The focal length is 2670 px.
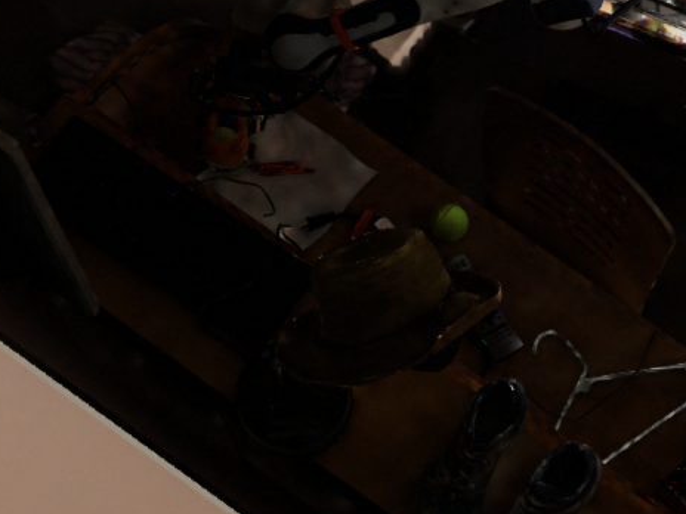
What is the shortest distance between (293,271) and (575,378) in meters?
0.617

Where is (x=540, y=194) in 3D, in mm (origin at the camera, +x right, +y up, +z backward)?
(339, 108, -4581)

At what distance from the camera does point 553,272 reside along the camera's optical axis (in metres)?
4.353

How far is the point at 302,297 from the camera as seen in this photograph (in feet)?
12.885

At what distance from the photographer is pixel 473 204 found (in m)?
4.398

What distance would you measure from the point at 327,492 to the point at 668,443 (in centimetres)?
58.9

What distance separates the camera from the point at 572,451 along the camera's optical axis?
3.820 metres

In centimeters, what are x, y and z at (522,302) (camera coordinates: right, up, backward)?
(29.2, -7.3, -434.3)

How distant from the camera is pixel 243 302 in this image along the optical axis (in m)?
3.903

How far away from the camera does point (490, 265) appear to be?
4.362m

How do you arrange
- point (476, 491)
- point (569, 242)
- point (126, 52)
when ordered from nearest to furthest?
point (476, 491), point (126, 52), point (569, 242)

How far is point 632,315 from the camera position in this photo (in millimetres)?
4332

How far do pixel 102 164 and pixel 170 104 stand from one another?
1.584 feet

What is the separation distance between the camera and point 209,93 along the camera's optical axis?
4343mm

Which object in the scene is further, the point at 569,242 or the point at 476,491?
the point at 569,242

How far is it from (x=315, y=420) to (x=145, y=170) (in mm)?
469

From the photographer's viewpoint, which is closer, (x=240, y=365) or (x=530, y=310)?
(x=240, y=365)
